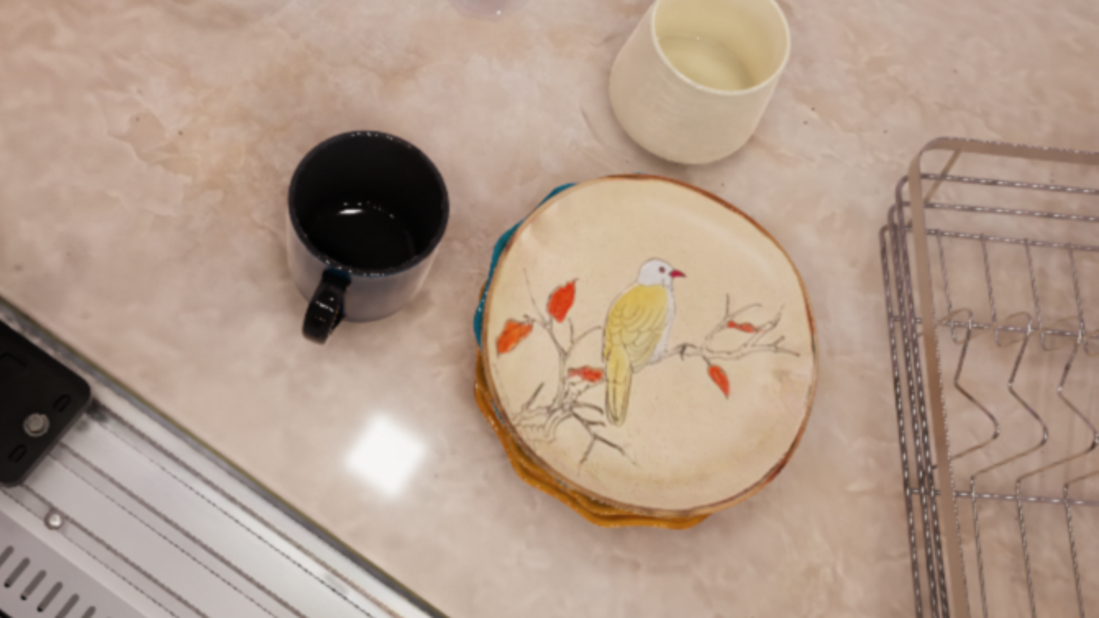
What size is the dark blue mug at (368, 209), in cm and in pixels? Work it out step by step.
Actual size ≈ 11.4 cm
Edges: (368, 131), (368, 322)
Apparent size = 322 - 131 = 191 px
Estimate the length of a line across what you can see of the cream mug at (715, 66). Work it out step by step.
Actual size ≈ 9.2 cm
Edges: (637, 26), (771, 95)
Apparent size = √((771 - 637)² + (95 - 26)²) = 151 px
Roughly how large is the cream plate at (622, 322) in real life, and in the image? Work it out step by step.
Actual size ≈ 19.6 cm
Edges: (487, 290), (813, 399)
Apparent size = √((813 - 487)² + (399 - 290)²) = 344 px
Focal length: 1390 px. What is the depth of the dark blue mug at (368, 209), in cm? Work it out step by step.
Depth = focal length · actual size / apparent size = 1390 · 11.4 / 191 = 83.0 cm
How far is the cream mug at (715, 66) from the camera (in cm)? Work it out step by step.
Depth = focal length · actual size / apparent size = 1390 · 9.2 / 151 = 84.7 cm
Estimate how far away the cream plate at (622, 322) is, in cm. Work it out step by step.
Depth = focal length · actual size / apparent size = 1390 · 19.6 / 344 = 79.2 cm
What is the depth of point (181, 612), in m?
0.754
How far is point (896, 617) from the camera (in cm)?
80.6
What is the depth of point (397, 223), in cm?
84.8
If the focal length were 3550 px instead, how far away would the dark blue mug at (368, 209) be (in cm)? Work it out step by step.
Depth = focal length · actual size / apparent size = 3550 · 11.4 / 191 = 211.9 cm
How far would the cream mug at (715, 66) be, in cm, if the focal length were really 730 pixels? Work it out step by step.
Depth = focal length · actual size / apparent size = 730 · 9.2 / 151 = 44.5 cm
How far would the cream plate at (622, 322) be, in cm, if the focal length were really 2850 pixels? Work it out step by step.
Depth = focal length · actual size / apparent size = 2850 · 19.6 / 344 = 162.4 cm
